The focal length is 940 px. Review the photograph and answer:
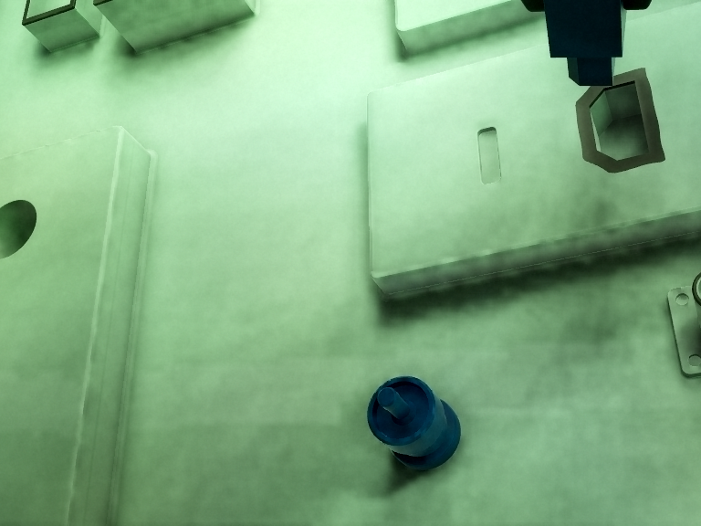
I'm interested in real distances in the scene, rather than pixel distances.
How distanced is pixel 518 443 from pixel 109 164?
12.4 centimetres

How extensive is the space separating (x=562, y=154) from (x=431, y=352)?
49 mm

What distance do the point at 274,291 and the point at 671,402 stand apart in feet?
0.297

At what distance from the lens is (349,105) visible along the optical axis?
9.10 inches

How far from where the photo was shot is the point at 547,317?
0.184 metres

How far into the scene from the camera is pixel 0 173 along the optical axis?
0.819ft

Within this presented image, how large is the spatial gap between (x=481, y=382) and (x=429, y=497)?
2.4cm

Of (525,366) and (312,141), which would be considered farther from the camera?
(312,141)

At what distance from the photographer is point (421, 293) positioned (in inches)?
7.79

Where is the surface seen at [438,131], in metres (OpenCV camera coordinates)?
(0.019, -0.029, 0.205)

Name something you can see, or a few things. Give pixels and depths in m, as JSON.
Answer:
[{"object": "small blue cylinder", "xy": [405, 414], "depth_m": 0.169}]

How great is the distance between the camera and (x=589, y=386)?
0.571 feet

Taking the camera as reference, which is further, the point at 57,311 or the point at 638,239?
the point at 57,311

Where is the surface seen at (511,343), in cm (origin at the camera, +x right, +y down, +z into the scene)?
(3.2, 1.6, 18.4)

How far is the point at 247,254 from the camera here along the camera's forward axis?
22.2cm

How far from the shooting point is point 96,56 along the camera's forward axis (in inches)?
11.02

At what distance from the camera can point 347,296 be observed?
0.205 meters

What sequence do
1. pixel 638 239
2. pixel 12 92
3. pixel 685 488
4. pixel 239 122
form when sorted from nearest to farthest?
pixel 685 488
pixel 638 239
pixel 239 122
pixel 12 92
